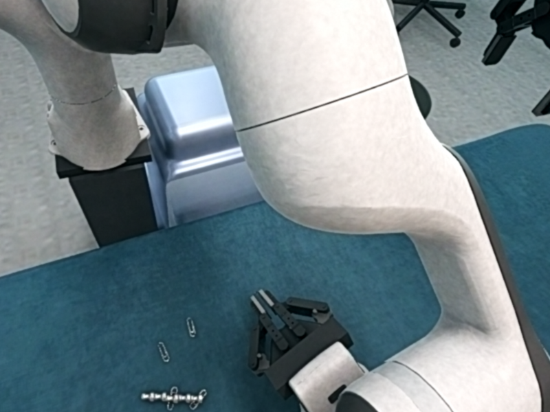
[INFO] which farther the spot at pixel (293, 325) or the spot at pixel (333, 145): the spot at pixel (293, 325)
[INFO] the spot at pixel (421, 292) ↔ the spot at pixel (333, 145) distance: 53cm
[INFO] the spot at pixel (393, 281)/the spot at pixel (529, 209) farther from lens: the spot at pixel (529, 209)
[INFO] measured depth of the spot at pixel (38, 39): 50cm
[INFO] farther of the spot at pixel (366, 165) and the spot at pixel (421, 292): the spot at pixel (421, 292)
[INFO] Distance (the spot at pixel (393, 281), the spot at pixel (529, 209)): 34cm
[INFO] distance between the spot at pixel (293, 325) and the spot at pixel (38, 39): 49cm
